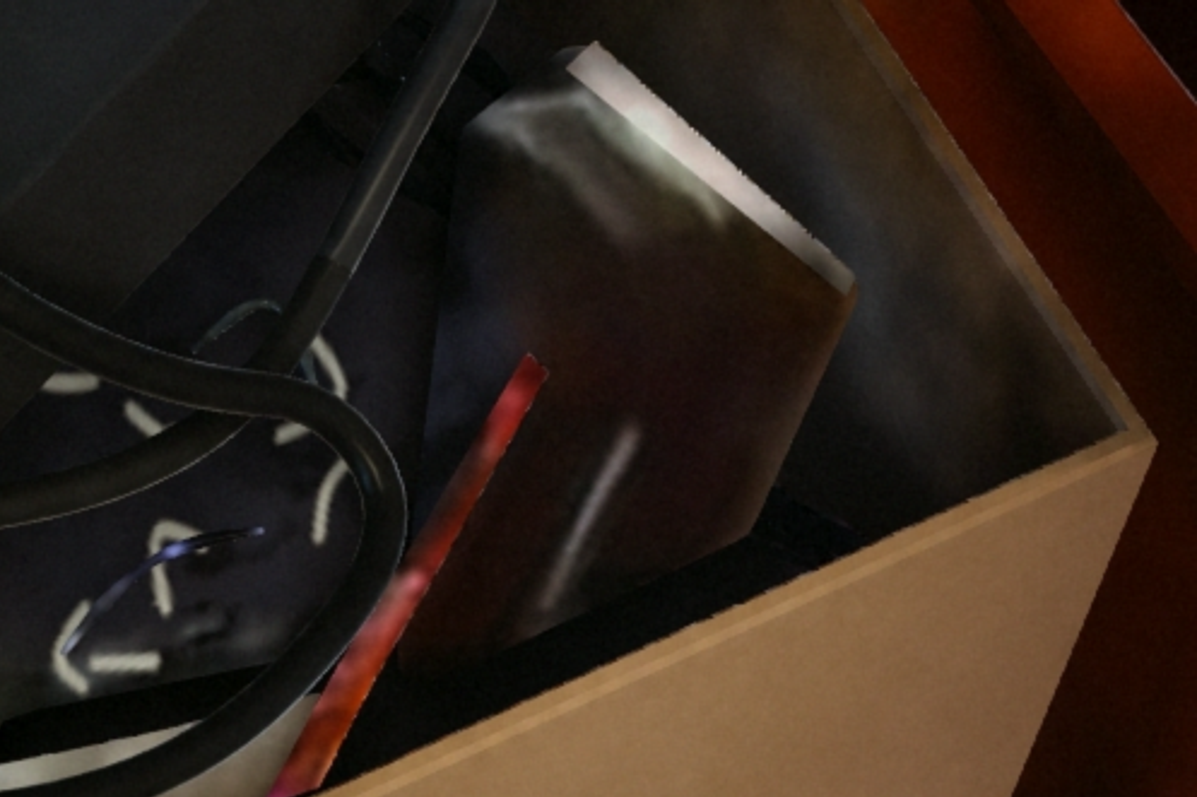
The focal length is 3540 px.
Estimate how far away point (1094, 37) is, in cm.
44.4
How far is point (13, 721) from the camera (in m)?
0.436
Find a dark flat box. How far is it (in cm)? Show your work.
Position in the image: (552, 364)
Edges: (426, 422), (755, 519)
Apparent span = sqrt((755 - 426)^2 + (519 - 422)^2) = 343 px
True span: about 4.1 cm
Distance = focal length * true span / apparent span = 3540 * 4.1 / 343 = 42.3 cm
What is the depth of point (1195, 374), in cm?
46.9
